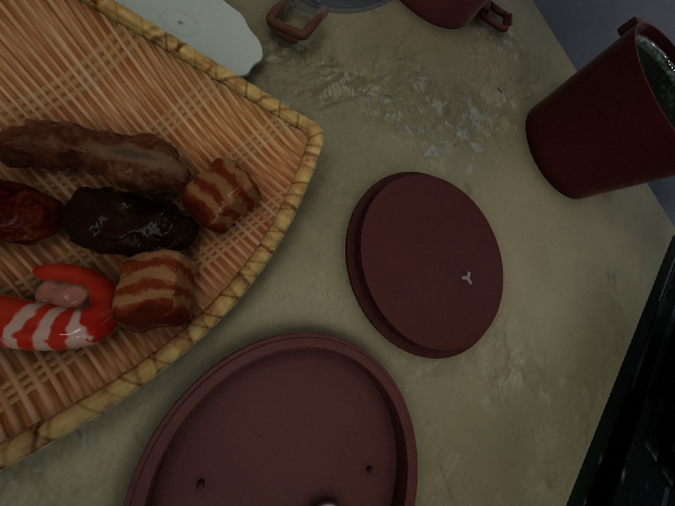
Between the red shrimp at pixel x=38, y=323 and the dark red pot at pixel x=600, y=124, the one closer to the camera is the red shrimp.
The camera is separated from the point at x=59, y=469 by 11.2cm.
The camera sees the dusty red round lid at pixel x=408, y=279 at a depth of 18.4cm.
